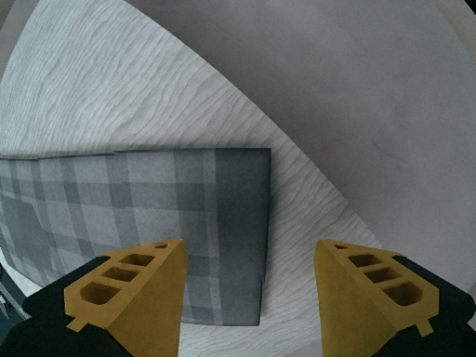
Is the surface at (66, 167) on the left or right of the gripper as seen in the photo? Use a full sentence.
Compared with the jaws, the surface at (66, 167) is off to the left.
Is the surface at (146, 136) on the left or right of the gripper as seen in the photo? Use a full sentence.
Compared with the jaws, the surface at (146, 136) is off to the left.
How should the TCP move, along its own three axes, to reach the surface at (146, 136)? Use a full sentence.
In the end effector's own frame, reaching the surface at (146, 136) takes a move of 5.4 cm left, 4.2 cm up and 3.2 cm forward.
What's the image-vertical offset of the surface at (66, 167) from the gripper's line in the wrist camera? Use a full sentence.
In the tool frame, the up-or-down offset from the tool line to the surface at (66, 167) is 2.8 cm up.
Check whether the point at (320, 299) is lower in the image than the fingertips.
Yes.
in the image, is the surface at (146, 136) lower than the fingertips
No.
